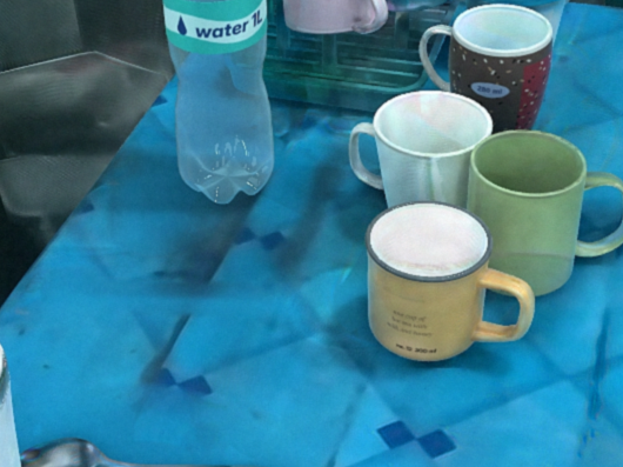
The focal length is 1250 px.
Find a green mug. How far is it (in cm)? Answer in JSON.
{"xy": [544, 197], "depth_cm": 84.8}
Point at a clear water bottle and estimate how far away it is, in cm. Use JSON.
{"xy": [230, 17], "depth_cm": 90.0}
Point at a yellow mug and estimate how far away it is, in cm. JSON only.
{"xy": [440, 286], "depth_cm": 80.7}
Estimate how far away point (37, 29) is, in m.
1.93
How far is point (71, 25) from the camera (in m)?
1.86
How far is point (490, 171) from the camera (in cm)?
92.4
